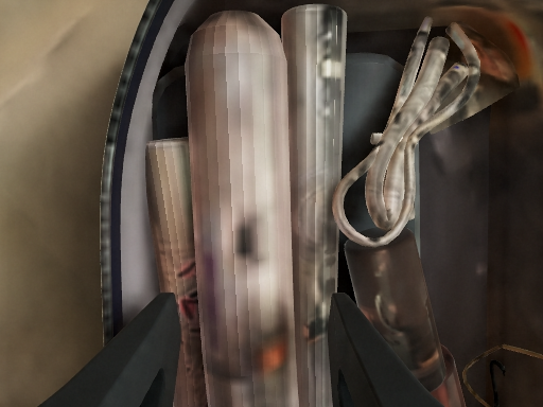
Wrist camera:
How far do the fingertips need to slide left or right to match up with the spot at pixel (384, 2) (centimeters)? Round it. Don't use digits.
three centimetres right
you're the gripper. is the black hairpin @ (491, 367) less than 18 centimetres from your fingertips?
yes
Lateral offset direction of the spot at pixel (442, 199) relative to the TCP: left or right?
right
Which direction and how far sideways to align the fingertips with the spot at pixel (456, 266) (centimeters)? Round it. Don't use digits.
six centimetres right
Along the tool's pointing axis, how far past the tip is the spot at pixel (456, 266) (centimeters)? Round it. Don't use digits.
four centimetres
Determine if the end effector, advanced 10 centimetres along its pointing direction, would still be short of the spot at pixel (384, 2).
no
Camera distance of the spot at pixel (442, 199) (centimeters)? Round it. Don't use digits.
thirteen centimetres
